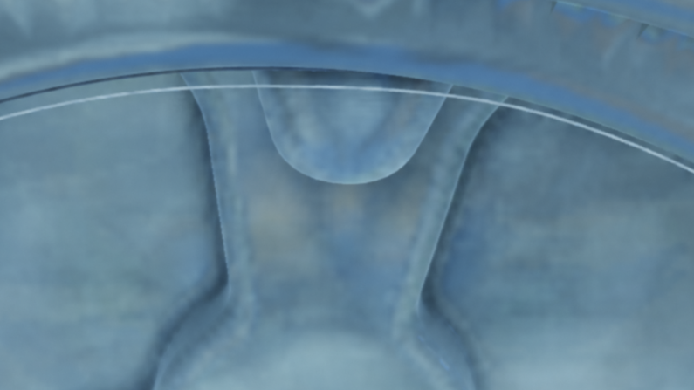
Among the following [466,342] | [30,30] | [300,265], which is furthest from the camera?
[466,342]

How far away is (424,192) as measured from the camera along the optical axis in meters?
0.197

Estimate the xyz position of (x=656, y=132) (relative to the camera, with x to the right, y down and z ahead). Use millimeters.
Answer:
(35, -7, 109)

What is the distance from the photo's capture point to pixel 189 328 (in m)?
0.221

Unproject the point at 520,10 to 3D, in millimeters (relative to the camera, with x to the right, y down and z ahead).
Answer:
(18, -19, 100)

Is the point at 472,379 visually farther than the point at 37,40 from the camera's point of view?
Yes

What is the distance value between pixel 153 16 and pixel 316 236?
0.103 metres

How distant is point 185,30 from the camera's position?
10.3cm

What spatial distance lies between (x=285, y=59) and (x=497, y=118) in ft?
0.358

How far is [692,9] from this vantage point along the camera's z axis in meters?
0.074

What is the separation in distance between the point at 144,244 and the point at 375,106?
111mm

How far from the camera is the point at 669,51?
10.2 cm

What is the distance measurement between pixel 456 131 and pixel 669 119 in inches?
3.40

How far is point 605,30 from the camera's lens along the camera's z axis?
0.101 metres

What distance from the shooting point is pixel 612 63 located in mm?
103

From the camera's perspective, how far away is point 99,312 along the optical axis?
0.750 ft

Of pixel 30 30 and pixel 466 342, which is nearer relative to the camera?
pixel 30 30

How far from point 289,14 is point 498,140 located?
0.116 m

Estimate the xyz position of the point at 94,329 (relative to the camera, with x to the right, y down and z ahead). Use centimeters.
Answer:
(-6.1, 3.2, 23.0)

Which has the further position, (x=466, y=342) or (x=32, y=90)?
(x=466, y=342)

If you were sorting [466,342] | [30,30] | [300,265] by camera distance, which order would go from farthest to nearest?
1. [466,342]
2. [300,265]
3. [30,30]

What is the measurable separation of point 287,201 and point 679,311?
9.8 cm

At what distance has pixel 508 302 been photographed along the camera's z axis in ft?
0.741
